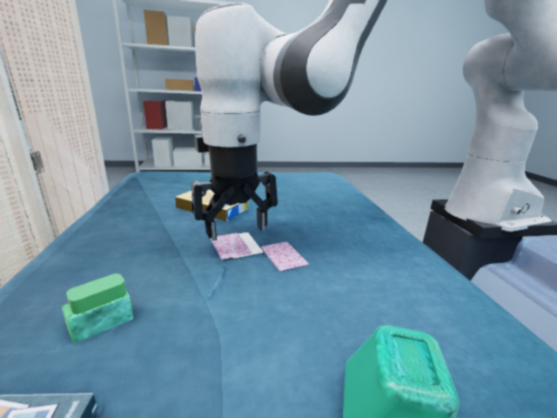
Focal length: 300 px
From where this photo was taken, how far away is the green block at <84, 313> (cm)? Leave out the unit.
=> 33.6
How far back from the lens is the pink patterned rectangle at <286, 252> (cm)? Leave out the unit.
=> 54.3
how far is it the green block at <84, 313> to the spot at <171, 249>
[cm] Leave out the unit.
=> 21.0
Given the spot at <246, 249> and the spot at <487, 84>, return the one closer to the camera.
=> spot at <246, 249>
